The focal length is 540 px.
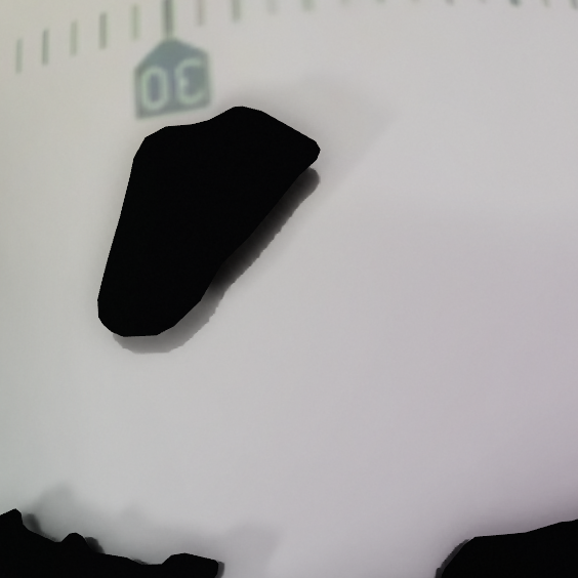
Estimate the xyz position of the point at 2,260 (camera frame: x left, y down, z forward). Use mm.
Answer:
(44, -5, 74)

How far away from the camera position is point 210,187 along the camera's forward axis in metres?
0.065

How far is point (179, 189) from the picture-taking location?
65 mm

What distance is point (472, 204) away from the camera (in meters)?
0.068

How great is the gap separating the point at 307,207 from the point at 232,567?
0.179ft

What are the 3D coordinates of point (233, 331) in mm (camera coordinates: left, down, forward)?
(8, 6, 72)

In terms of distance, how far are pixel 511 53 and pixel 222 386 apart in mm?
62

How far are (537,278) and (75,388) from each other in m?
0.068

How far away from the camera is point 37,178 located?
2.86 inches

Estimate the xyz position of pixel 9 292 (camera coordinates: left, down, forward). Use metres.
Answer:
(0.042, 0.000, 0.074)

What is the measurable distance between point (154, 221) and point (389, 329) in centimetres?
3.4

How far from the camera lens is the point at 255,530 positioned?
0.073 metres

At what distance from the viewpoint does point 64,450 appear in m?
0.075

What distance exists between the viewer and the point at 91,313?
0.240 ft

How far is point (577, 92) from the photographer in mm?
65

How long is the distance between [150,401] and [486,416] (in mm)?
48

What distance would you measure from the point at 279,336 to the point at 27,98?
2.07 inches

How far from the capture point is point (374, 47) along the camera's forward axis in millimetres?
68
